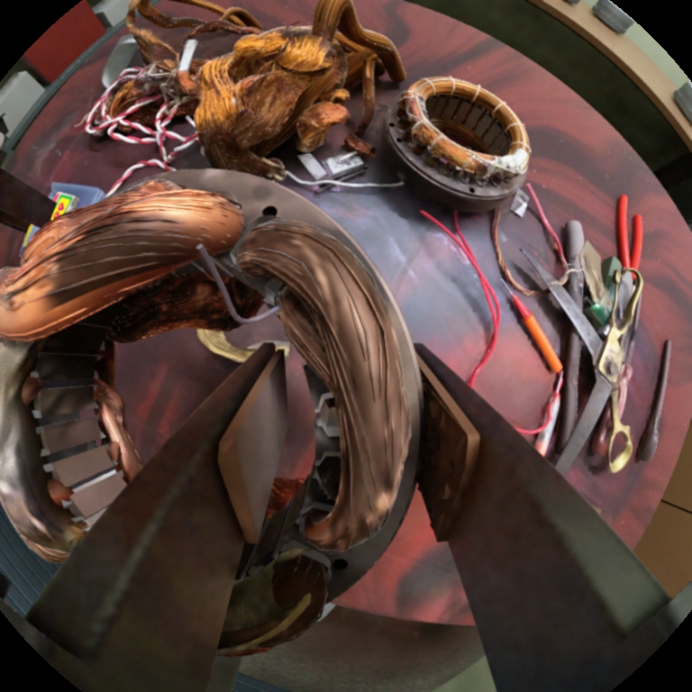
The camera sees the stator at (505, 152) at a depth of 18.2 cm.
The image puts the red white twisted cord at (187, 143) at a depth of 16.1 cm.
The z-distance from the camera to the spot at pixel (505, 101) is 22.1 cm.
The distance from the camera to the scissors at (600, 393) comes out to 18.8 cm.
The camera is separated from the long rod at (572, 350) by 19.9 cm.
